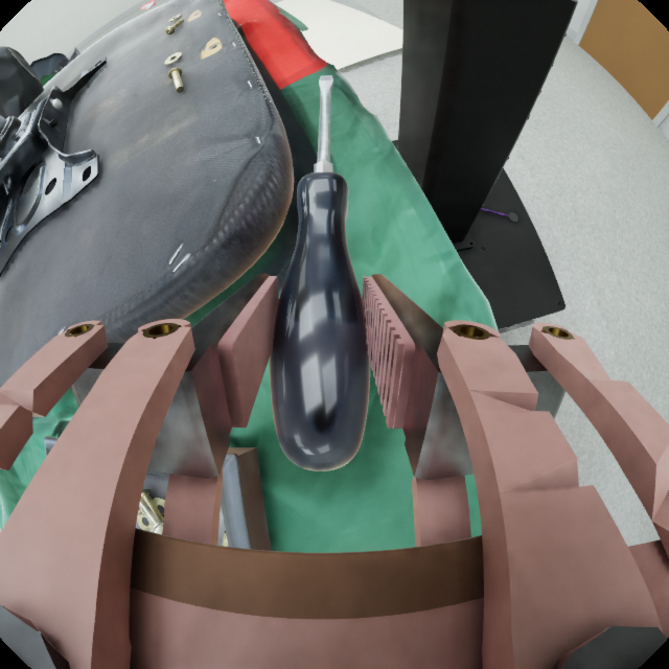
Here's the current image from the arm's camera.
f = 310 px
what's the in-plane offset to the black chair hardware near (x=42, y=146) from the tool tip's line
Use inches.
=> left: 9.8 inches, up: 4.9 inches
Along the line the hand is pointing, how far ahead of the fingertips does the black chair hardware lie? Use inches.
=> about 4.2 inches
